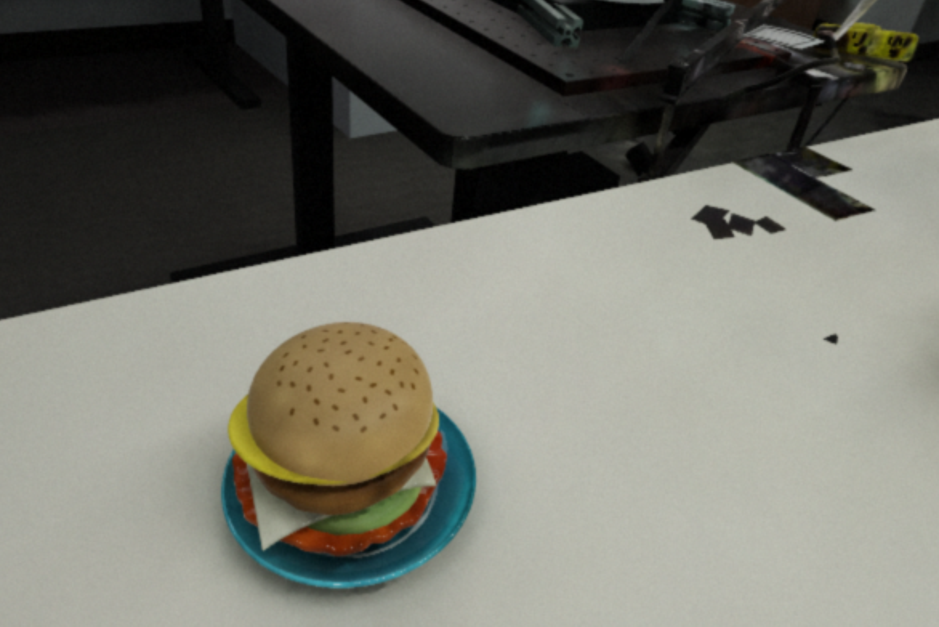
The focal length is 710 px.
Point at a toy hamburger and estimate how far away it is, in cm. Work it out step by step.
Pixel: (326, 387)
Edge pixels: (278, 464), (402, 340)
Span in pixels = √((402 − 278)² + (464 − 340)²) = 175 px
Physical span ≈ 6.1 cm
Depth = focal length × physical span / span in pixels = 710 × 6.1 / 175 = 24.7 cm
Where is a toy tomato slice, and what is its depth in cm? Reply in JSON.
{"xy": [338, 544], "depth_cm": 24.5}
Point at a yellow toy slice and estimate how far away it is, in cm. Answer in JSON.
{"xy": [241, 425], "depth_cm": 24.7}
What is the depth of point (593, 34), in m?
0.704
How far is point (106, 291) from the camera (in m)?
1.592
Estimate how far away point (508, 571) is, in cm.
26.5
